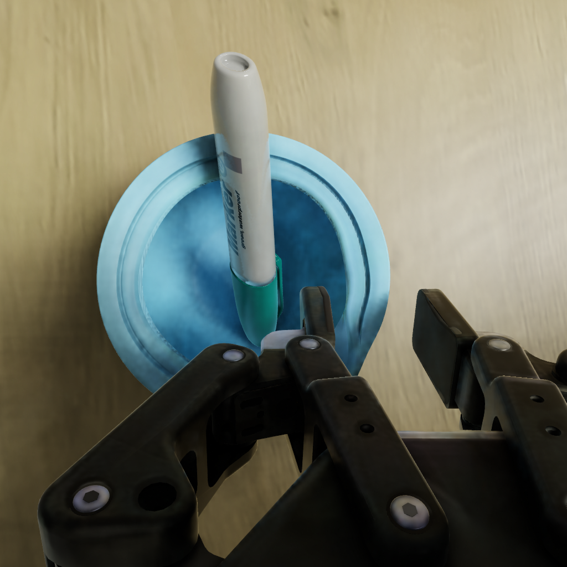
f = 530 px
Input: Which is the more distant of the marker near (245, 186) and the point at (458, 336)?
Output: The marker near (245, 186)
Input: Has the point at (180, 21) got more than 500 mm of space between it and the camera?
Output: No
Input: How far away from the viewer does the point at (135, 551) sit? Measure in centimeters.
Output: ~7.6 cm
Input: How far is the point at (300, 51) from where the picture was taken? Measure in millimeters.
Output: ~255 mm
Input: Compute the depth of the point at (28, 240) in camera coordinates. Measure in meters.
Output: ~0.253 m
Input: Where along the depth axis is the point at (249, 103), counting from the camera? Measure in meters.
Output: ~0.143 m
